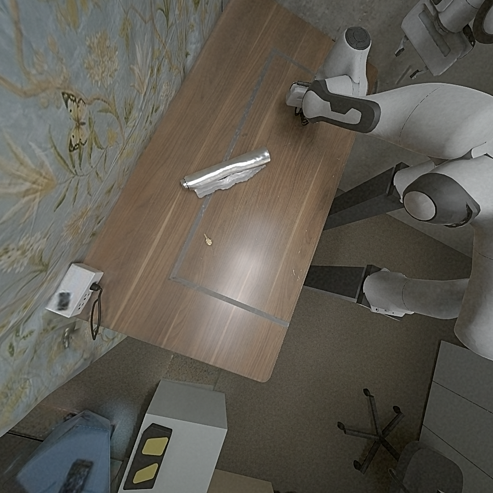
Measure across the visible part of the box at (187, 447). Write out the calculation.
Physical span ~ 50.2 cm
Opposite edges: (139, 432), (218, 458)
Apparent span = sqrt((218 - 139)**2 + (458 - 432)**2) = 83 px
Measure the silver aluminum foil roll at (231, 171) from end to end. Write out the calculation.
Physical span ~ 33.1 cm
Opposite edges: (186, 190), (269, 157)
Apparent span = sqrt((269 - 186)**2 + (190 - 157)**2) = 89 px
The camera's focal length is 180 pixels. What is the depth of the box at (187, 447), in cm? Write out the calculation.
Distance from the camera = focal length * physical span / apparent span = 180 * 50.2 / 83 = 108.9 cm
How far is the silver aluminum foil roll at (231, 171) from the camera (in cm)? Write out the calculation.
Distance from the camera = focal length * physical span / apparent span = 180 * 33.1 / 89 = 66.9 cm
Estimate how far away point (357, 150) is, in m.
1.31
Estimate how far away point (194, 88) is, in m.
0.69
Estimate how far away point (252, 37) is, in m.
0.75
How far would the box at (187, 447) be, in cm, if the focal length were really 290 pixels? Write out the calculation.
Distance from the camera = focal length * physical span / apparent span = 290 * 50.2 / 83 = 175.4 cm
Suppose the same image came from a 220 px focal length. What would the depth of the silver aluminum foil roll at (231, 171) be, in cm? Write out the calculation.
Distance from the camera = focal length * physical span / apparent span = 220 * 33.1 / 89 = 81.8 cm
